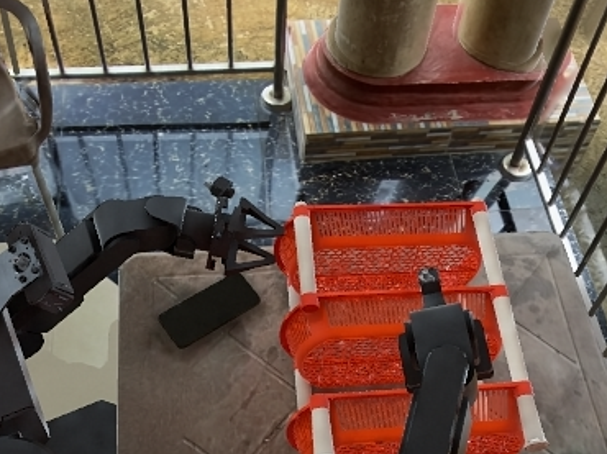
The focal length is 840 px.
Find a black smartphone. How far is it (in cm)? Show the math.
Pixel: (191, 315)
Edge pixels: (167, 334), (250, 285)
Apparent size = √((250 - 167)² + (334 - 285)²) = 96 px
Physical size ≈ 16.3 cm
Depth = focal length · physical size / apparent size = 840 · 16.3 / 96 = 142.6 cm
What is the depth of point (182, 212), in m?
1.206
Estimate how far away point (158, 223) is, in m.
1.187
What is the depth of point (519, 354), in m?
1.186
